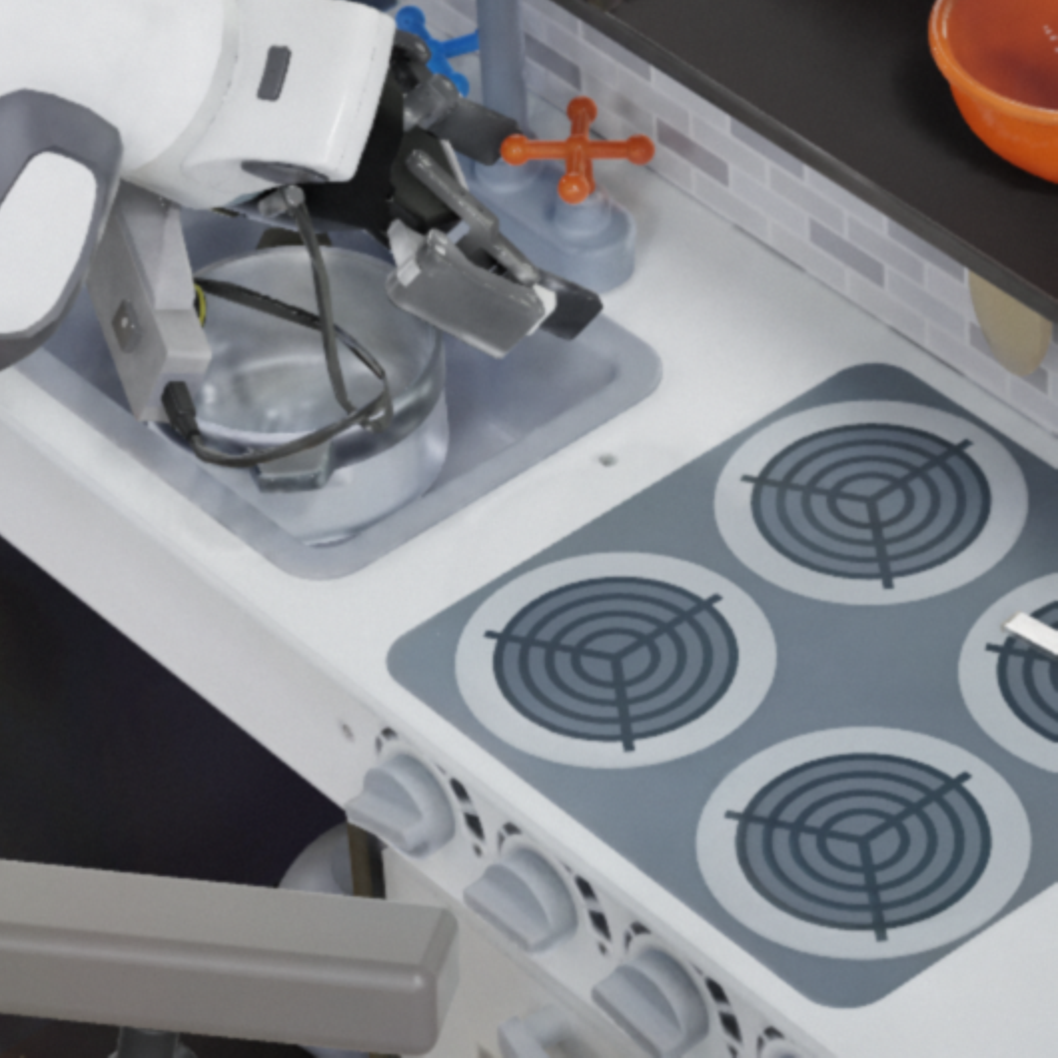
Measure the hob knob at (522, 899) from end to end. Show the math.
Physical size ≈ 4.0 cm
Opposite edges: (489, 866), (566, 944)
Apparent size = √((566 - 489)² + (944 - 866)²) = 110 px
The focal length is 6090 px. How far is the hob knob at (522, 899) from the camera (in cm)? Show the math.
Distance from the camera = focal length × physical size / apparent size = 6090 × 4.0 / 110 = 221.5 cm
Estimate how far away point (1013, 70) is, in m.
2.129
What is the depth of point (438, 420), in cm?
241.7
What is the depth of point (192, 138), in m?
2.212
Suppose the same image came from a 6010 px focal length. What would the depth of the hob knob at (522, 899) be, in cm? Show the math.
Distance from the camera = focal length × physical size / apparent size = 6010 × 4.0 / 110 = 218.5 cm
